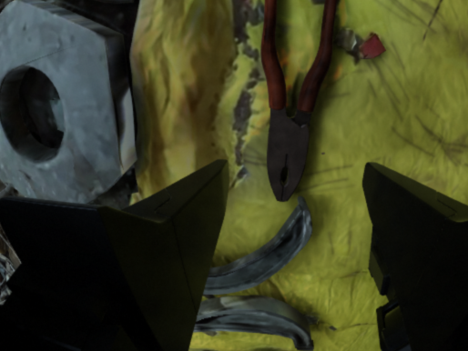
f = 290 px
the spot at pixel (105, 49) lateral side relative to the gripper - left
camera-to-red handled pliers near (294, 130) distance - 0.21 metres
approach-axis distance from the jaw tips to the grey plate near (88, 166) - 0.05 metres
Up/down to aim the gripper at the dark grey curved scrap near (288, 320) (camera frame) - down
the grey plate near (88, 166) left/right from fingers - left: 0.14 metres
